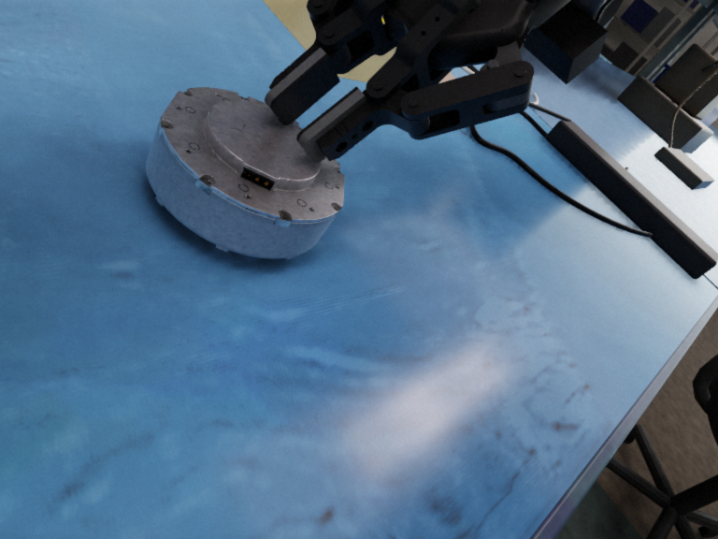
Input: I want to know how far the power strip at <660, 222> is from the black cable at <555, 192>. No need to be exact.
Output: 19 cm
Input: What's the distance from my viewpoint to the black cable at <555, 192>? No need to be exact.
Output: 59 cm
Input: Which one is deeper in the image, the surface at <492, 219> or the power strip at <660, 222>?
Output: The power strip at <660, 222>
Input: From the camera's point of view, how much farther is the surface at <572, 353> than the motor housing at <254, 163>? No need to be exact.
Output: 13 cm
Input: Depth comparison between the surface at <7, 54> and the surface at <348, 211>: which is farther?
Output: The surface at <348, 211>
Input: Find the depth of the surface at <207, 365>. No need to be exact.
Output: 21 cm
Input: does the surface at <280, 369> exceed 16 cm in distance from the camera
(yes/no)
Output: Yes
Input: Say the depth of the surface at <516, 94>. No need to be exact.
Output: 23 cm
